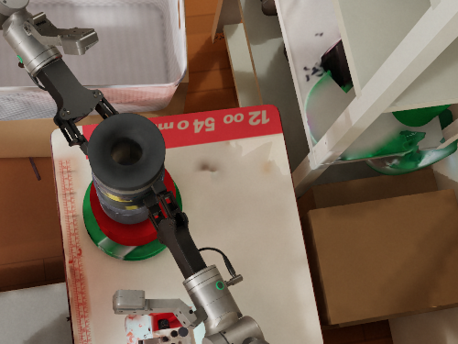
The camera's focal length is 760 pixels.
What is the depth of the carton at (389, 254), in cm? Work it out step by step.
Physical size ≈ 26.0 cm
Edge pixels: (380, 199), (399, 312)
Apparent size = √((399 - 380)² + (312 - 199)²) = 115 px
Distance = focal length × physical size / apparent size = 760 × 26.0 / 115 = 171.8 cm
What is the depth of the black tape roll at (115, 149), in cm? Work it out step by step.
Physical size ≈ 10.9 cm
Edge pixels: (89, 161), (164, 161)
Apparent size = 164 - 89 = 75 px
Distance = focal length × physical size / apparent size = 760 × 10.9 / 75 = 110.5 cm
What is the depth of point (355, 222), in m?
1.755
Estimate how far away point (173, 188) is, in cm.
154.4
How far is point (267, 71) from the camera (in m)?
2.249
